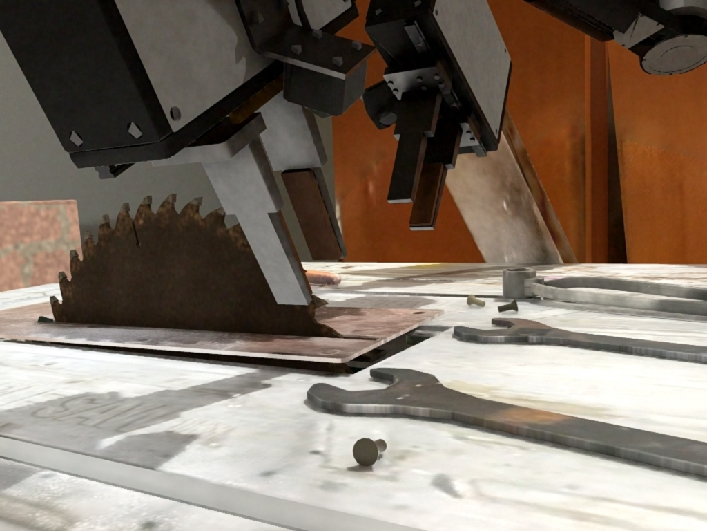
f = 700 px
[request] Is the brown throat plate at (360,344) less than 0.15 metres out from the lens? Answer yes or no.
[reply] No
[request] Is the open end wrench at (531,333) less than 0.5 metres out from the lens? Answer yes or no.
[reply] Yes
[request] Is the dark screw at (366,451) less than 0.09 metres out from the lens? Answer yes or no.
[reply] No
[request] Is the orange handled paint brush at (330,277) less than 0.8 metres out from the lens? Answer yes or no.
[reply] Yes
[request] Is pixel (565,439) less than 0.46 metres out from the lens? Answer yes or no.
[reply] Yes
[request] Is pixel (295,1) less than 0.2 metres out from the lens? Answer yes or no.
[reply] No
